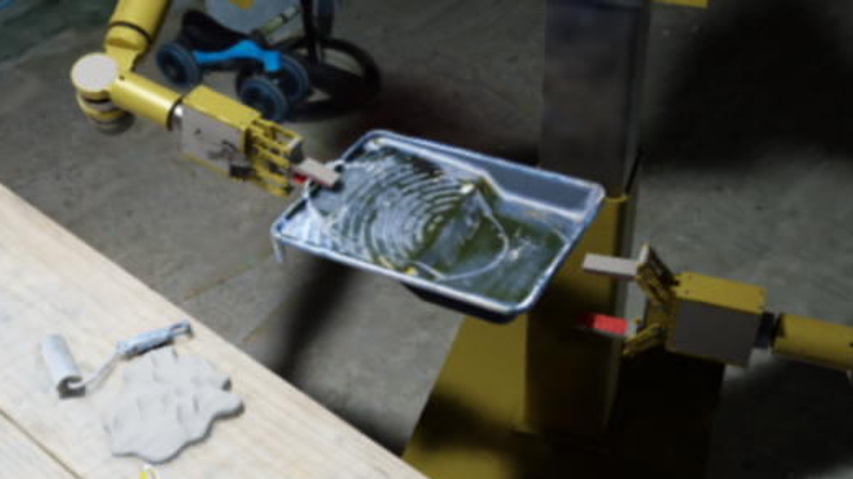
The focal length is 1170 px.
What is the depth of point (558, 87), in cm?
157.6
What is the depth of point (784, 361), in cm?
256.2
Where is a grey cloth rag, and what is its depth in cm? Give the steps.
Location: (177, 410)
Opposite edges: (110, 437), (216, 370)
Apparent size = √((216 − 110)² + (437 − 370)²) = 125 px
Real size ≈ 15.8 cm
Distance = focal length × real size ÷ apparent size = 1170 × 15.8 ÷ 125 = 147.9 cm
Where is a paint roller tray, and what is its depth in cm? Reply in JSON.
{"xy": [514, 227], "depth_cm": 145.7}
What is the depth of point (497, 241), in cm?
143.6
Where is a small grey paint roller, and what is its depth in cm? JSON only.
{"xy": [66, 371], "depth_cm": 151.6}
